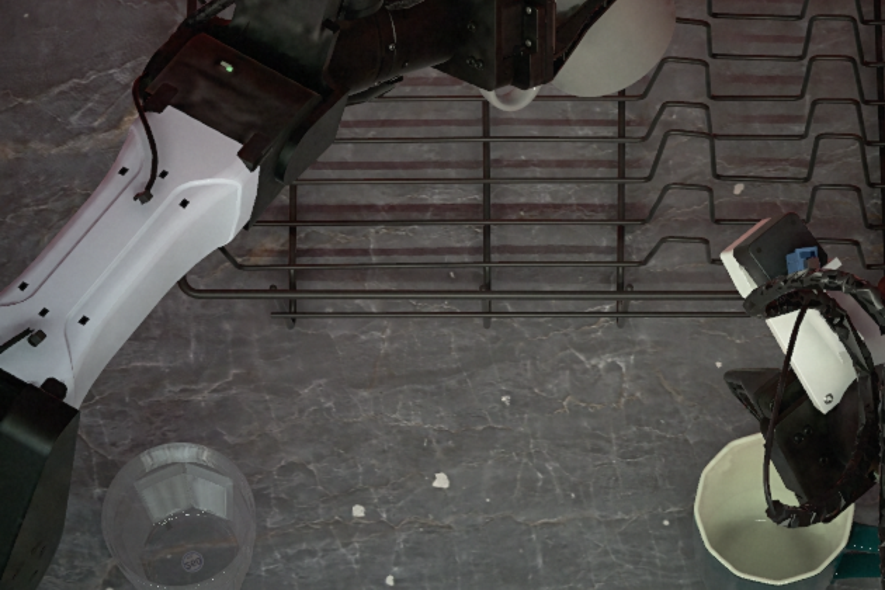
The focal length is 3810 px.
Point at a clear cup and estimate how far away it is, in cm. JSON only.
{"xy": [170, 512], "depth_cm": 208.9}
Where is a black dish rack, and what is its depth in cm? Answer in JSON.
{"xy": [292, 266], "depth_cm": 213.3}
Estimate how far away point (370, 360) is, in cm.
214.0
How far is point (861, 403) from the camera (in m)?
1.804
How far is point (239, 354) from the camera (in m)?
2.141
